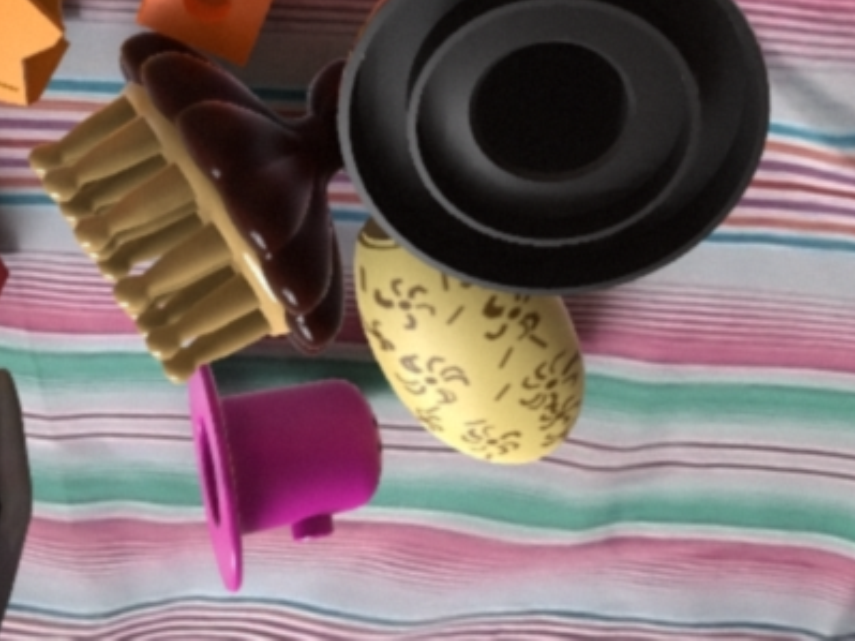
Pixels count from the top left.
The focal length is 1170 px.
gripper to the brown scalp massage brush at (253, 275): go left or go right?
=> Left.
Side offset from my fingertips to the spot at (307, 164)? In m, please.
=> Left by 0.036 metres.
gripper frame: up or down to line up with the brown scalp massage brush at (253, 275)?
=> Down.
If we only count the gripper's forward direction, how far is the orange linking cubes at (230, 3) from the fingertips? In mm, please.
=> 122 millimetres.
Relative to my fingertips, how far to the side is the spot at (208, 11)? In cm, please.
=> Left by 5.3 centimetres.
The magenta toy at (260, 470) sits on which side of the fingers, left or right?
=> Left.
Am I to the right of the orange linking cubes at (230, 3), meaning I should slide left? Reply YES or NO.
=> YES.
